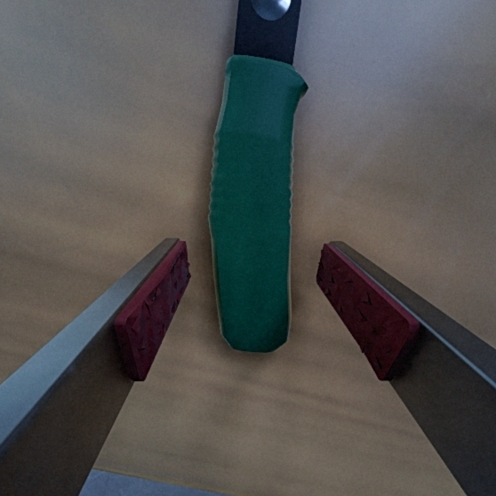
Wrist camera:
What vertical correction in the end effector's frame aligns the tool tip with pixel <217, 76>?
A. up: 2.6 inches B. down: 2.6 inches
A
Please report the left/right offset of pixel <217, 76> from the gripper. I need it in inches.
Left: 0.6 inches
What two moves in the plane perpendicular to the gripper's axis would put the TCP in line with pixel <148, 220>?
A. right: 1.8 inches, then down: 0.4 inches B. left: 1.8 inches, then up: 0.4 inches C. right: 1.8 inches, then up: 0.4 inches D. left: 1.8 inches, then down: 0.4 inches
B
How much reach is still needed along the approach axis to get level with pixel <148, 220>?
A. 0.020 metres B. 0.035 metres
A
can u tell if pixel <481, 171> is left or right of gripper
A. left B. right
B
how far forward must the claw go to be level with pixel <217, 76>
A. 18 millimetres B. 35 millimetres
B
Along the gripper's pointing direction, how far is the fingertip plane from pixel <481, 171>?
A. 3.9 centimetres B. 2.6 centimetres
B
